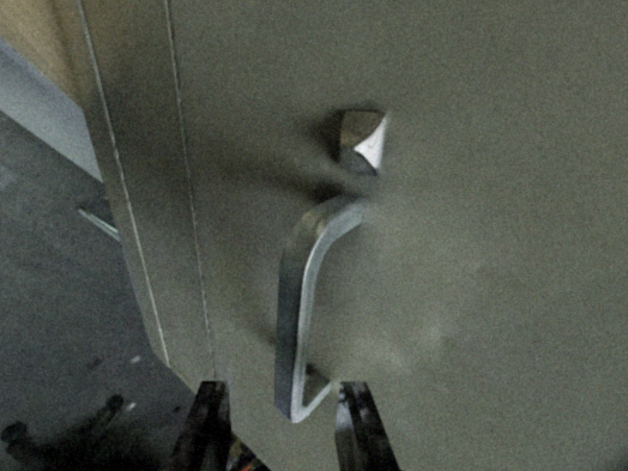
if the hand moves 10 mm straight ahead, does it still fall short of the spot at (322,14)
yes
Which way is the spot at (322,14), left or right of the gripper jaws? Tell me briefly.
From what I can see, right.
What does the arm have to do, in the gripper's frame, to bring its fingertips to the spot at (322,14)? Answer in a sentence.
Move the gripper 11 mm to the right, 104 mm up and 26 mm forward.
